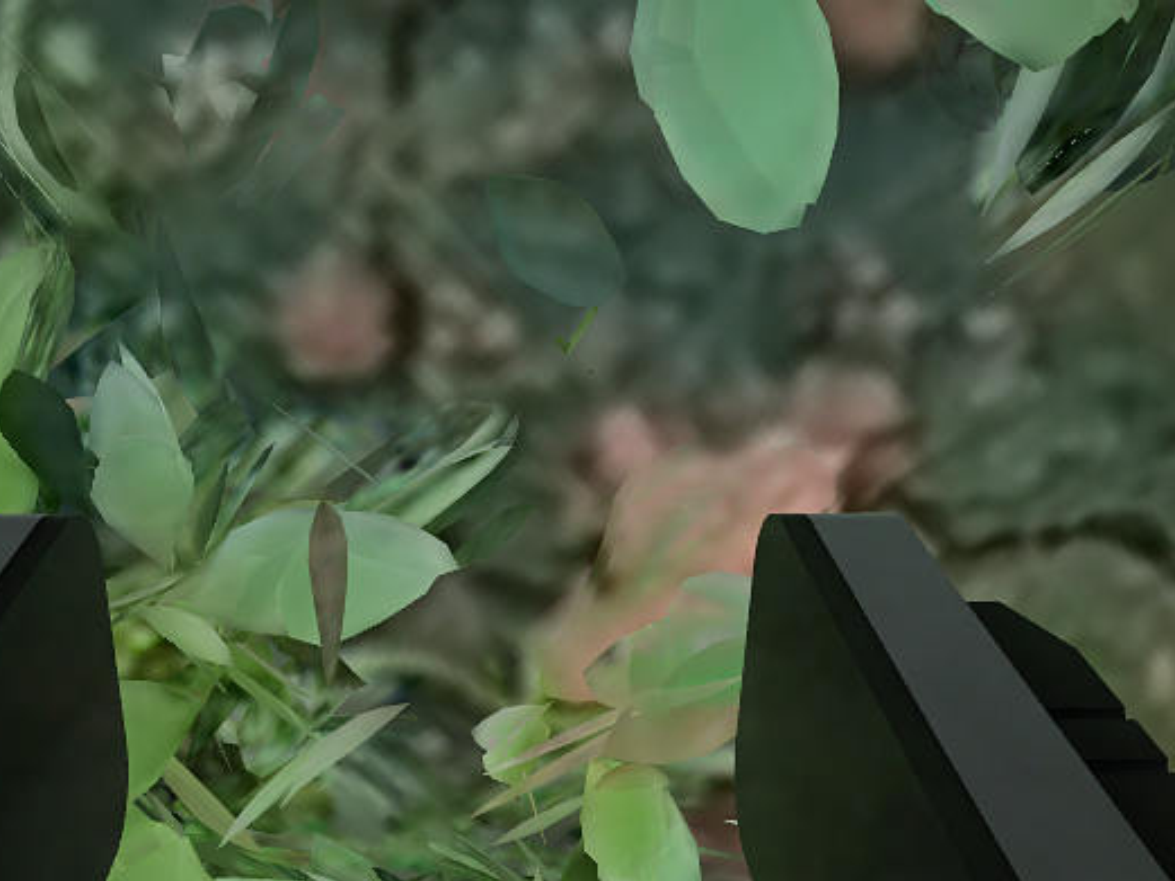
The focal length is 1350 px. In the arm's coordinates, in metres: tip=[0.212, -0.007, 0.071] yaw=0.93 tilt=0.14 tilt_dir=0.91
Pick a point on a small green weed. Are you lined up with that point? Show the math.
Small green weed: pixel (743, 147)
Spot straight below the gripper: (344, 310)
Error right in the image ≈ 0.031 m
Error up in the image ≈ 0.022 m
Image right, in the arm's axes = (cos(yaw), sin(yaw)) = (cos(0.93), sin(0.93)) = (0.598, 0.802)
Image up, in the arm's axes = (-sin(yaw), cos(yaw)) = (-0.802, 0.598)
Move = error right × image right + error up × image up = 0.031 × (0.598, 0.802) + 0.022 × (-0.802, 0.598) = (0.001, 0.038) m
Goal = tip + move = (0.212, -0.007) + (0.001, 0.038) = (0.213, 0.031) m
Distance to move = √(0.001² + 0.038²) = 0.038 m
Lined up (within 0.02 m)? 0.038 ≥ 0.02, so no
